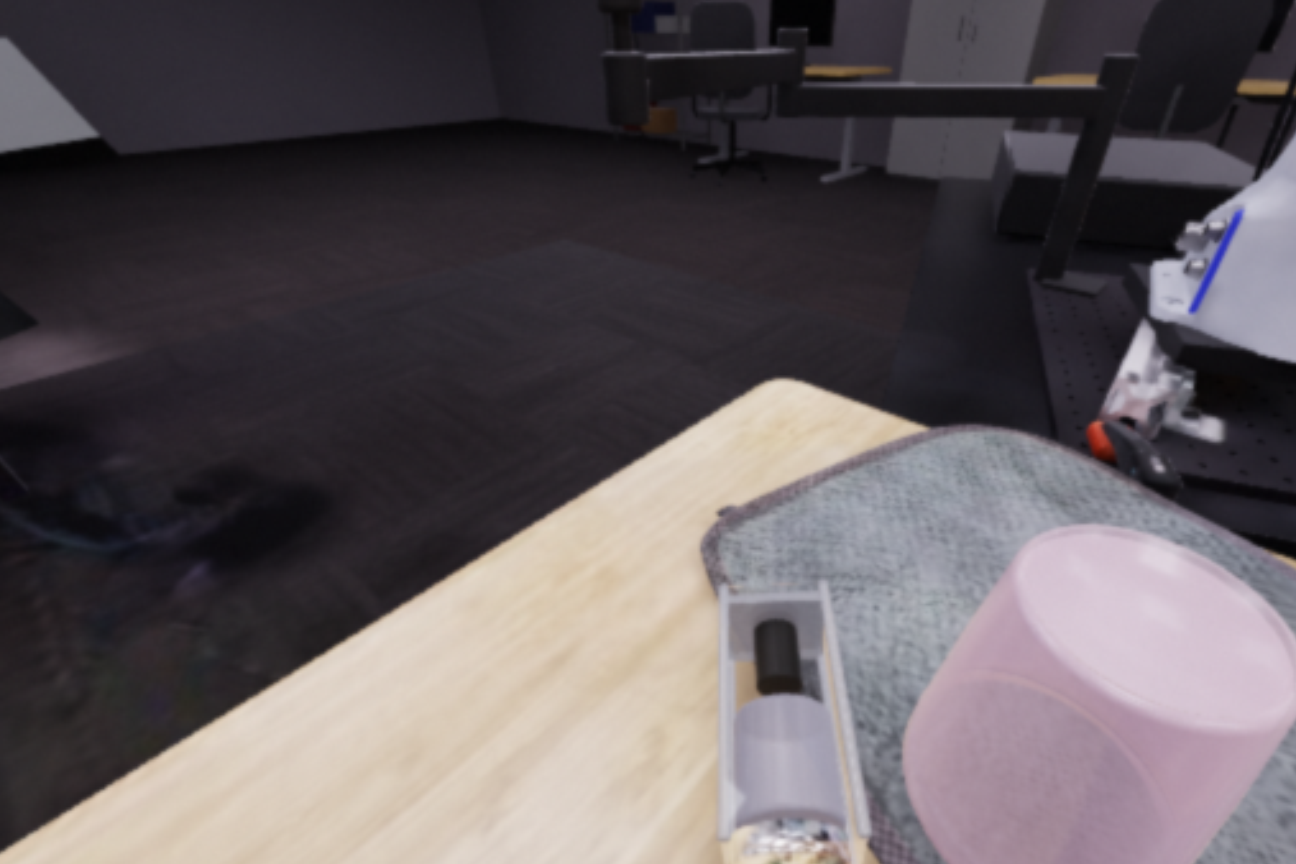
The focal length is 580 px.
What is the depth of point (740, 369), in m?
2.03
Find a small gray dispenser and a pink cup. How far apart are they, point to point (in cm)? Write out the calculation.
Small gray dispenser: pixel (775, 788), depth ≈ 14.4 cm
Pink cup: pixel (1108, 714), depth ≈ 11.2 cm
Offset in the image plane ≈ 6.8 cm
Depth offset = 14.4 − 11.2 = 3.2 cm
Straight-line distance = √(offset in the image plane² + depth offset²) = √(6.8² + 3.2²) = 7.5 cm
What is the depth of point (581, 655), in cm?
21.8
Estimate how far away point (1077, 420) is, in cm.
46.2
